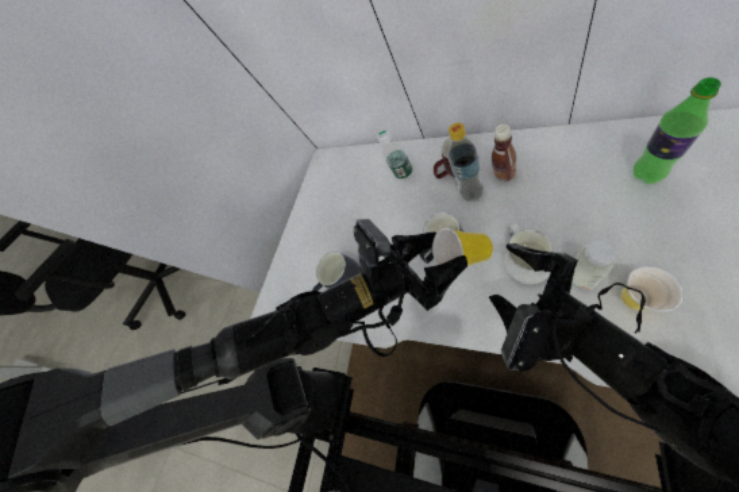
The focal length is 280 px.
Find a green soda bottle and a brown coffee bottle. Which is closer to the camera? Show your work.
Green soda bottle: pixel (682, 119), depth: about 46.8 cm
Brown coffee bottle: pixel (505, 157), depth: about 64.4 cm
Depths: 46.8 < 64.4
Closer: green soda bottle
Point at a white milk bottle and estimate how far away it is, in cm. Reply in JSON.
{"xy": [587, 273], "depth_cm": 48.5}
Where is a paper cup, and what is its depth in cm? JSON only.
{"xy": [655, 293], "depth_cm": 50.2}
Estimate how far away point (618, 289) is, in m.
0.541
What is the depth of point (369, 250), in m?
0.358
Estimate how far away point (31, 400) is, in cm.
24.4
